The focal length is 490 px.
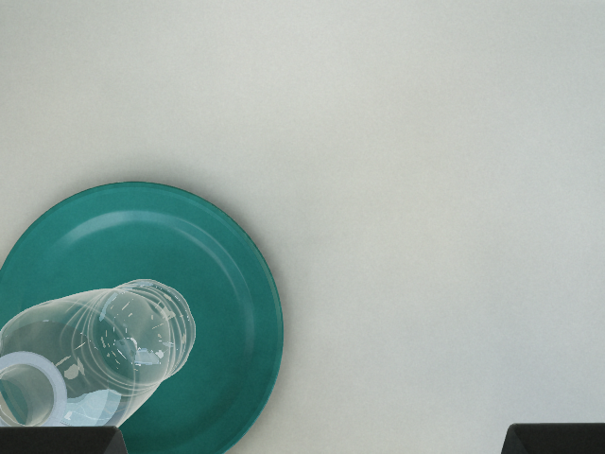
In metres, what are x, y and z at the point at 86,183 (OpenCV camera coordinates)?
(-0.131, -0.026, 0.298)

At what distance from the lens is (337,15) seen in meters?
0.291

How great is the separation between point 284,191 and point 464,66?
128 millimetres

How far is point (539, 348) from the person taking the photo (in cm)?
28.5

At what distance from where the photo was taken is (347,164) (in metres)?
0.291

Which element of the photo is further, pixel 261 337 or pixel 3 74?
pixel 3 74

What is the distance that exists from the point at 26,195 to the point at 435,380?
269mm

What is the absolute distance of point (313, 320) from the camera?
0.956 ft

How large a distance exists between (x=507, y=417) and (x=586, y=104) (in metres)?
0.186

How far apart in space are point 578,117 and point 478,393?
0.170 m

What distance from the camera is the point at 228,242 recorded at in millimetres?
281

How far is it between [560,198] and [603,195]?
24mm

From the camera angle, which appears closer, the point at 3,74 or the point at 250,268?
the point at 250,268

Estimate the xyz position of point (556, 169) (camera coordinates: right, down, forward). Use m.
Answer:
(0.147, -0.033, 0.285)

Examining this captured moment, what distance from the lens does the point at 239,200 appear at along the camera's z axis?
29.4 cm

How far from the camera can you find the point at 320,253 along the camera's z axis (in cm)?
29.1

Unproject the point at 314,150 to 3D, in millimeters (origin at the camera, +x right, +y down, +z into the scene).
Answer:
(7, -45, 292)

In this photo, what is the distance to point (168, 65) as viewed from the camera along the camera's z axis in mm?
296

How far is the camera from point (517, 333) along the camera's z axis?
0.937 ft

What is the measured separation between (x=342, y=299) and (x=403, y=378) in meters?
0.058
